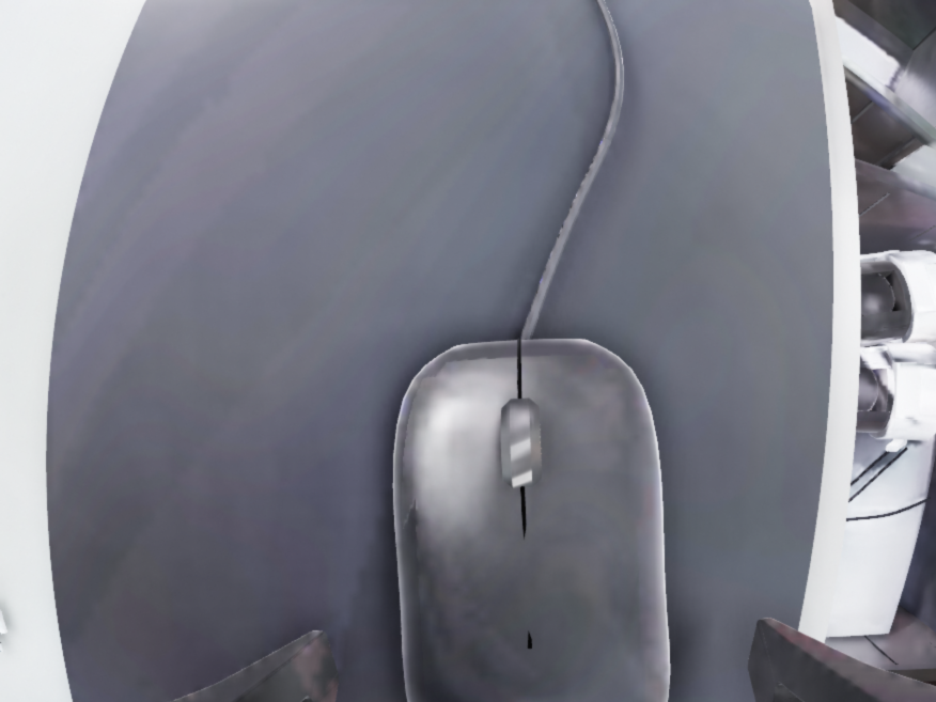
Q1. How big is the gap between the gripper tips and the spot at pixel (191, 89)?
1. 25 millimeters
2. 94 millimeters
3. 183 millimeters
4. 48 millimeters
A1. 3

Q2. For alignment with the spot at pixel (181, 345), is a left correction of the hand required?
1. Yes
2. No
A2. 1

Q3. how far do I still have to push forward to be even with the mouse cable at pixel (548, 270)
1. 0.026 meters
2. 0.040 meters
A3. 2

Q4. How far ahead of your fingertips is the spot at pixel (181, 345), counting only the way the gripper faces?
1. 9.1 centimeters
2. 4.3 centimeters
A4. 2

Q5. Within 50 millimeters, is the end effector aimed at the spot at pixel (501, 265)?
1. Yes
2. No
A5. 2

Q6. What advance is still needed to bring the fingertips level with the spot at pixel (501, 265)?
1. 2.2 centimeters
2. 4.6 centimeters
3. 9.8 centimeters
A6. 2

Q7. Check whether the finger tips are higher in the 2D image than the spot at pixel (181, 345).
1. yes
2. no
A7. 2

